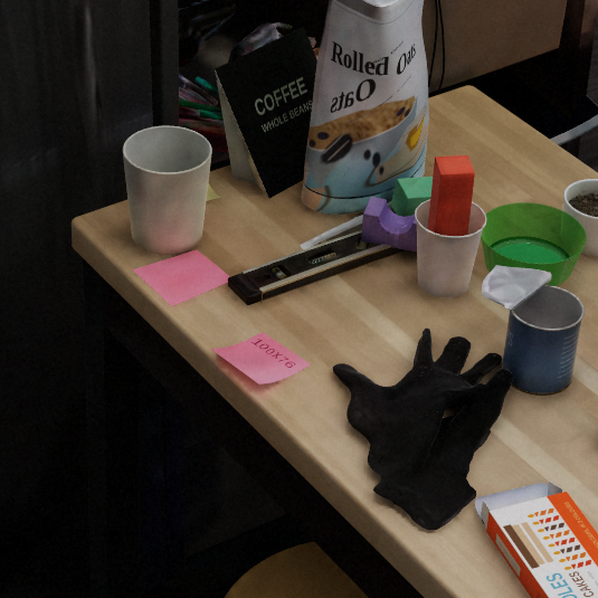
the metal can near (542, 367) distance from lens ... 2.01 m
camera depth of point (34, 394) ... 2.71 m
true distance the metal can near (542, 367) to the black glove near (416, 480) ... 0.20 m
point (100, 589) range from camera ... 2.57 m
